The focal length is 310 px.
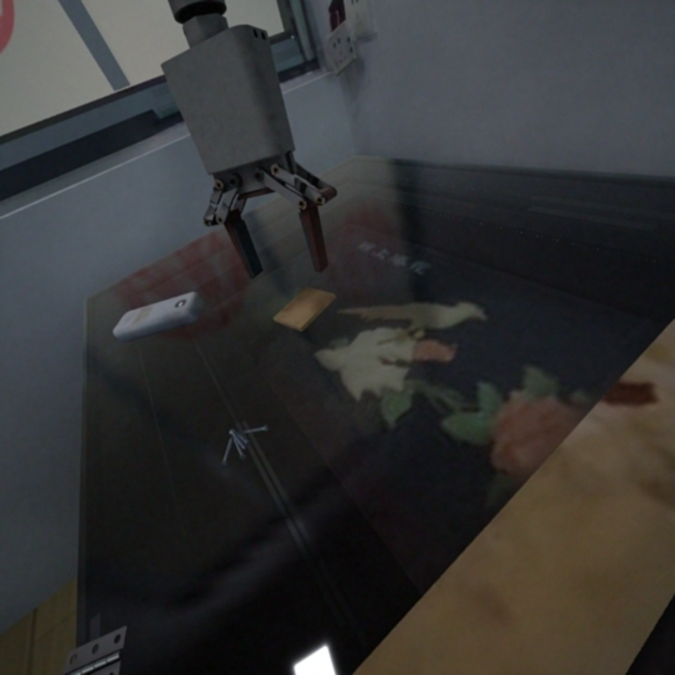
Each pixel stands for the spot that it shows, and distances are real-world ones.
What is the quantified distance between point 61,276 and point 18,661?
1.278m

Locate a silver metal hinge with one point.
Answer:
[110,656]

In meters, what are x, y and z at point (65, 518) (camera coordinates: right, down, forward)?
(-0.891, 0.591, 1.019)

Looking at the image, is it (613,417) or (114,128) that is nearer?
(613,417)

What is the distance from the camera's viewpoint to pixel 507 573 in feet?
0.621

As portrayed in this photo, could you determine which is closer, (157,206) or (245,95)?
(245,95)

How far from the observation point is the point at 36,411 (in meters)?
0.834

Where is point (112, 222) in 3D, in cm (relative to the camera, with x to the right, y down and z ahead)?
(-53.9, -27.4, 74.4)

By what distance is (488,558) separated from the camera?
0.197 m

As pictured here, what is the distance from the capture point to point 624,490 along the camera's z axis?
20.1cm

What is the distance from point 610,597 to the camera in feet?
0.560

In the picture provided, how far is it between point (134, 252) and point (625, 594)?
38.94 inches

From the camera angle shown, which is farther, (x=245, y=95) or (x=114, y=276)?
(x=114, y=276)

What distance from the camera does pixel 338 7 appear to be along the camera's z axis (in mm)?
749

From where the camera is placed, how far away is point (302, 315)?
1.486ft

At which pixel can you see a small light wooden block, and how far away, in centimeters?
[301,315], 45.3 centimeters

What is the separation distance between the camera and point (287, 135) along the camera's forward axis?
268 millimetres

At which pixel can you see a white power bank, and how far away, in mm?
[152, 317], 533 mm

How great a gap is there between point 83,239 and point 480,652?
0.962 meters

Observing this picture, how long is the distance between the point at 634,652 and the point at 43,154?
108.5 centimetres
